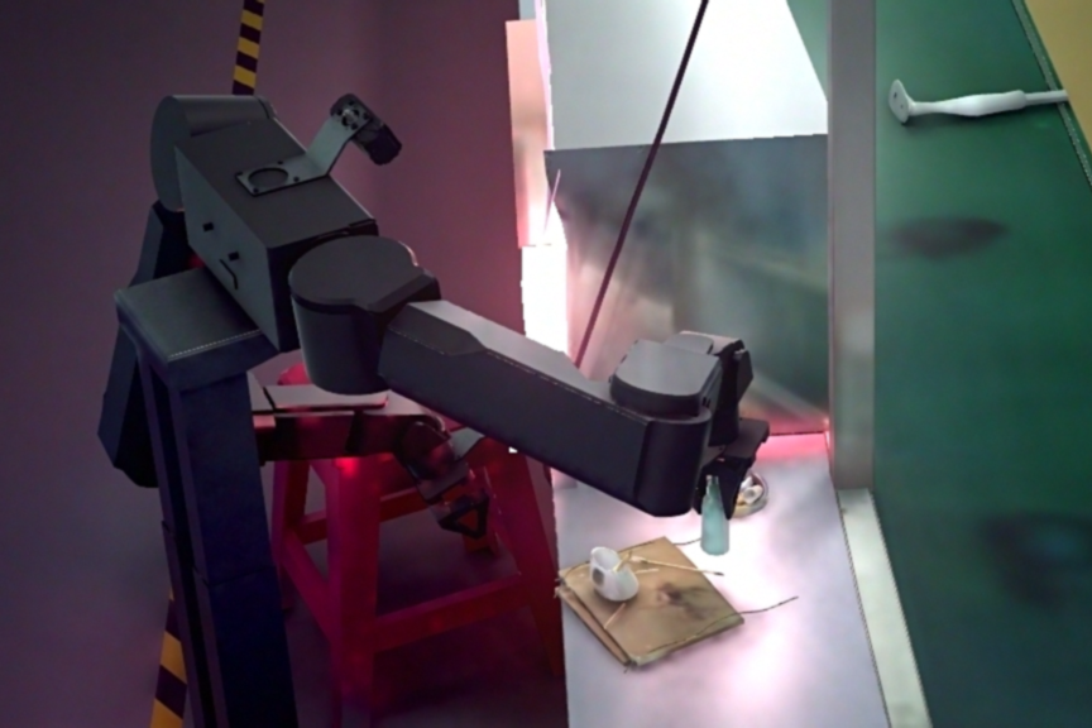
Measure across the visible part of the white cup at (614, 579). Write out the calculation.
Real span ~ 5.9 cm
Endpoints: (590, 555), (631, 596)
Span in the image = sqrt((631 - 590)**2 + (596 - 555)**2) = 58 px
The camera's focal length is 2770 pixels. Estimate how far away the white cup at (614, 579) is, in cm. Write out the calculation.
Distance from the camera = focal length * real span / span in the image = 2770 * 5.9 / 58 = 281.8 cm
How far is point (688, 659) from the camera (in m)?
2.738
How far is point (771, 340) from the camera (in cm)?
301.0
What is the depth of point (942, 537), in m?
2.901
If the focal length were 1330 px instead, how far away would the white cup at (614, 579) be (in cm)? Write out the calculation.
Distance from the camera = focal length * real span / span in the image = 1330 * 5.9 / 58 = 135.3 cm
